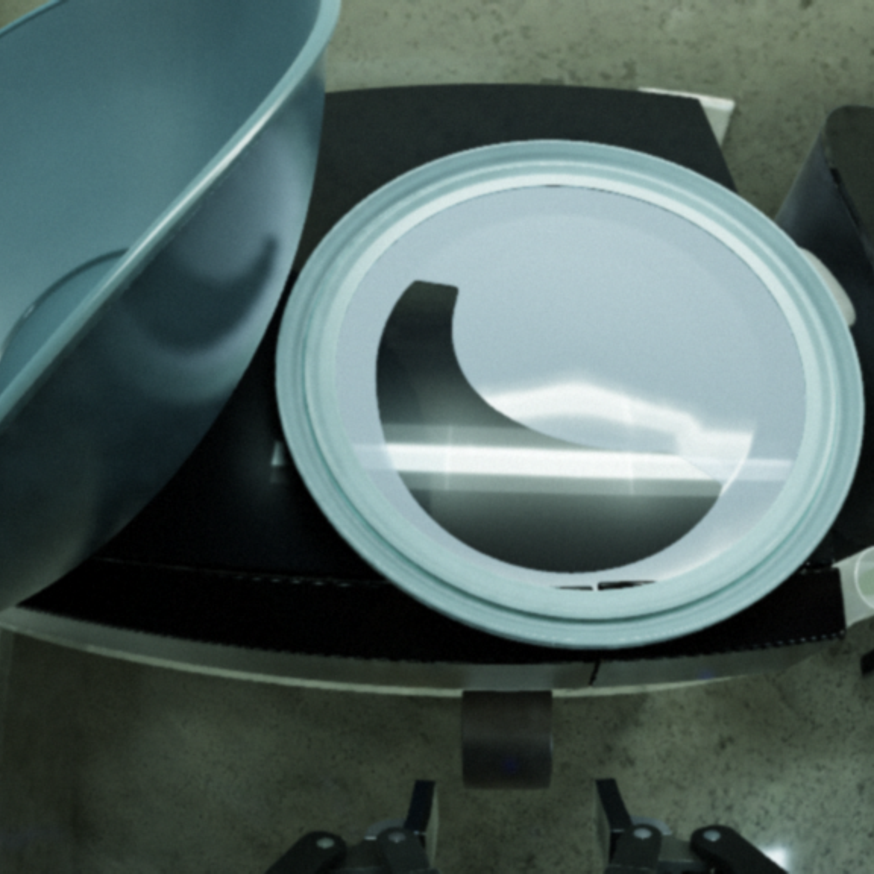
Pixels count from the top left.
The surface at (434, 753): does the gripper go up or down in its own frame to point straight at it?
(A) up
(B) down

B

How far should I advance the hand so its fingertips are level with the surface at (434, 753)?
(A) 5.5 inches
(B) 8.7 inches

B

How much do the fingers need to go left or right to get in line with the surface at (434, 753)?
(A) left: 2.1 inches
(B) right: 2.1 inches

A

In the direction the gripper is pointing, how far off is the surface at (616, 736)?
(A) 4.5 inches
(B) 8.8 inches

B

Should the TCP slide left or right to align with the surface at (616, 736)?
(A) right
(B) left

A

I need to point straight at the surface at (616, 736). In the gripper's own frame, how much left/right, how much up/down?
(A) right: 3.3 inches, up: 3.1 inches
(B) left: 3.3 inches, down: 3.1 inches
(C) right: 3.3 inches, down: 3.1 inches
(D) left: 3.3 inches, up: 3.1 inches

C

